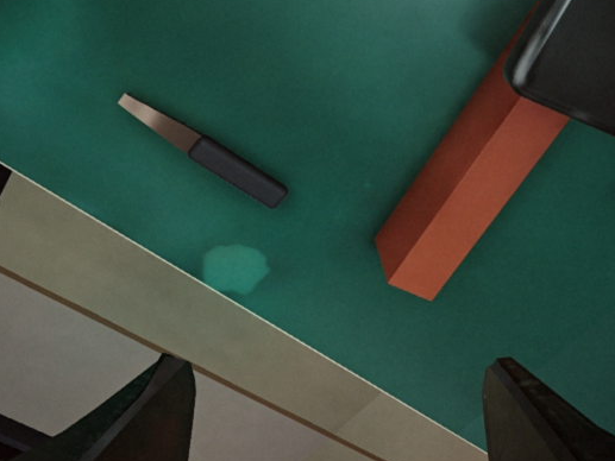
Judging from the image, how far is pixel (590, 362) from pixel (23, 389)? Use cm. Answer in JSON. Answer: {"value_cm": 117.9}
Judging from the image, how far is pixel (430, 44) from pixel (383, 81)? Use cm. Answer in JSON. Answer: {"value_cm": 2.6}
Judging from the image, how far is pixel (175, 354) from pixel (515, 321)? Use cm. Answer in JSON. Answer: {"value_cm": 103.4}
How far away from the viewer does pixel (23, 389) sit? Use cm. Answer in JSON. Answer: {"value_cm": 139.5}
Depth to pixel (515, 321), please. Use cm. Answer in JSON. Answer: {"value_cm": 42.0}
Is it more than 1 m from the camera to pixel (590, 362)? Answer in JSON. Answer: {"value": false}
